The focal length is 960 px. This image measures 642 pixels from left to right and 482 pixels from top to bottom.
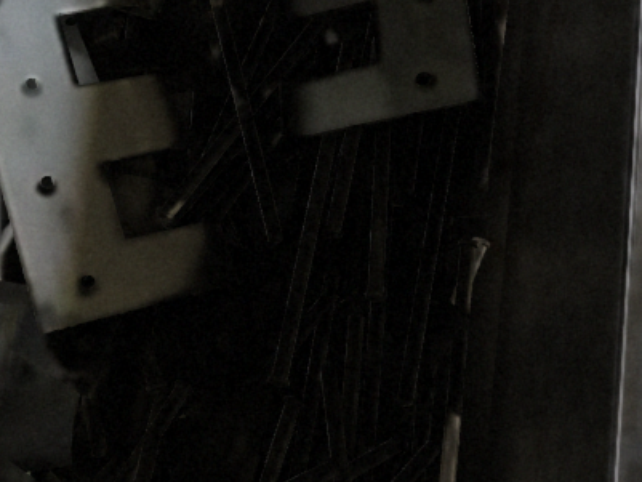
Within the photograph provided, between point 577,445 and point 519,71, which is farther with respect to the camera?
point 519,71

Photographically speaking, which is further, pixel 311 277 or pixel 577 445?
pixel 311 277

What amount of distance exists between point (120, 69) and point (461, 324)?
0.116m

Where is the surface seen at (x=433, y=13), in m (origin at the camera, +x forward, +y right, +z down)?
(0.251, 0.029, -0.060)

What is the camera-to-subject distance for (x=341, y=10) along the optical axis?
26.9 centimetres

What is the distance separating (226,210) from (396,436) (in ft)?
0.243

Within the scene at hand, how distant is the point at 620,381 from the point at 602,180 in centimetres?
4.0

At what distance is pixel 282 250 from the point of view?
9.77 inches

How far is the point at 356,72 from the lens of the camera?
0.250 metres

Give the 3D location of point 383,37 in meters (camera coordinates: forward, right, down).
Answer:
(0.252, 0.017, -0.054)

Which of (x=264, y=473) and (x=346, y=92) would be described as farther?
(x=346, y=92)

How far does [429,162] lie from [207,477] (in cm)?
10.2

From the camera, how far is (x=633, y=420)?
0.142 meters

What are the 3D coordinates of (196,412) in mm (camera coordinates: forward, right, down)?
(240, -31, 43)

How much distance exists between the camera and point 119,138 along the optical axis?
0.241 m

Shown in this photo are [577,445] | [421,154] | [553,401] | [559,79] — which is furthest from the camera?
[421,154]

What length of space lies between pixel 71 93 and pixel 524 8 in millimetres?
138

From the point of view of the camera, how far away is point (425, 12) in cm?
25.2

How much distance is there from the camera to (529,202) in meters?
0.241

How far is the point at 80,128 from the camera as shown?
9.39 inches

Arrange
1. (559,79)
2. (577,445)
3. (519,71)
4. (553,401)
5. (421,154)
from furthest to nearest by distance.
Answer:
(519,71), (421,154), (559,79), (553,401), (577,445)

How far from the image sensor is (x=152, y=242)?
0.236 meters
